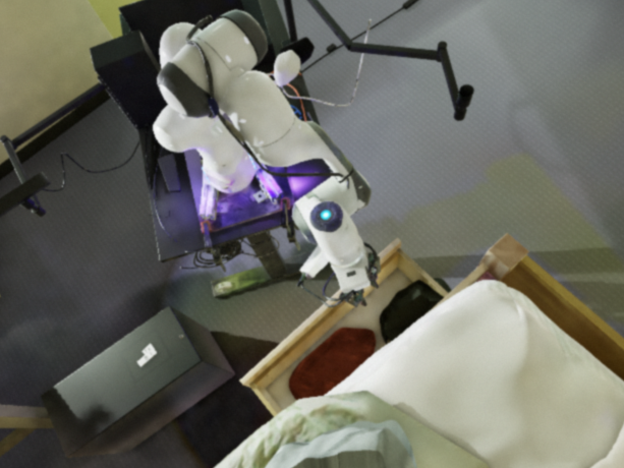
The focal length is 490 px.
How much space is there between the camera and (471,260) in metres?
2.162

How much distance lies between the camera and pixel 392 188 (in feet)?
7.633

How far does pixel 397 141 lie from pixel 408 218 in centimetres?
40.5

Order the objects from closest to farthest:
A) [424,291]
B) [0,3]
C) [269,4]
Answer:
[424,291]
[269,4]
[0,3]

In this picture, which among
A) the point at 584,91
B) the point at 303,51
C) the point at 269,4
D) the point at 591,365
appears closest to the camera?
the point at 591,365

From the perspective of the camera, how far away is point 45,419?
173.0 cm

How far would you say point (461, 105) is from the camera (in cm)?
112.1

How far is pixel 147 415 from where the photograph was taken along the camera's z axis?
1769 millimetres

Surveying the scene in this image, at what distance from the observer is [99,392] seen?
166.2 centimetres

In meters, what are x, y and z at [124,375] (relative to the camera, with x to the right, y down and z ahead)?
(-0.648, 0.491, 1.674)

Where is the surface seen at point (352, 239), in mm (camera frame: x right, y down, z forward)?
(84, 12, 1026)

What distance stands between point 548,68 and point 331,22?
1.599 meters

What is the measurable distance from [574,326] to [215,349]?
4.414ft

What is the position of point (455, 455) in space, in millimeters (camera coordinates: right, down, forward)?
(238, 368, 831)

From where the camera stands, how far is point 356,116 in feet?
8.178

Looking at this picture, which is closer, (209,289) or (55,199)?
(209,289)

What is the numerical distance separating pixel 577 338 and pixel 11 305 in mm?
2370

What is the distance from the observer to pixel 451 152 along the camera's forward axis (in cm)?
236.2

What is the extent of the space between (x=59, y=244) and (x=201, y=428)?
1171mm

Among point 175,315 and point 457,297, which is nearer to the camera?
point 457,297

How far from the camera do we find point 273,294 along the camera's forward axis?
220.2 cm

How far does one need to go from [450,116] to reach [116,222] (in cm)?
172.9

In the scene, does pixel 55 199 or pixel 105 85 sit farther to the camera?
pixel 55 199
